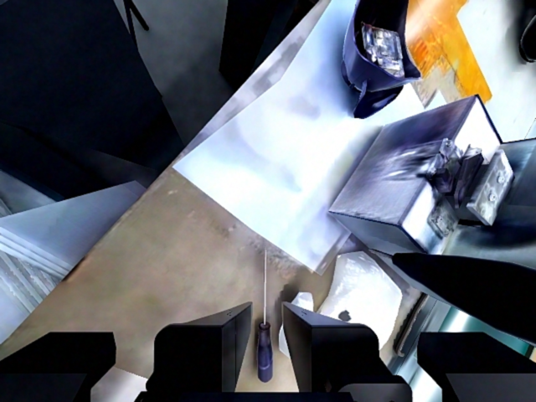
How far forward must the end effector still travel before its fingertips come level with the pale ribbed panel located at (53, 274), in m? Approximately 0.154 metres.
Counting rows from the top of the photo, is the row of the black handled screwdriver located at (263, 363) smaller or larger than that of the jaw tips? Larger.
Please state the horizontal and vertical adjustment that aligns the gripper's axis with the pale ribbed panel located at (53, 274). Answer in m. Left: 0.352 metres; down: 0.031 metres.
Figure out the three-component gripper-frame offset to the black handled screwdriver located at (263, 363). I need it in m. Left: 0.004 metres; down: 0.069 metres; forward: 0.029 metres.
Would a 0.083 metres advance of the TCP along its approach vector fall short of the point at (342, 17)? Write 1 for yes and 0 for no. 0
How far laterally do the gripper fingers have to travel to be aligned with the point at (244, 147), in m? Left: 0.021 metres.
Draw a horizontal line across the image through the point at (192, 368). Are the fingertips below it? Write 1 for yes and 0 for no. 0.
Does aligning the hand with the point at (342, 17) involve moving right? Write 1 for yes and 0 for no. 1
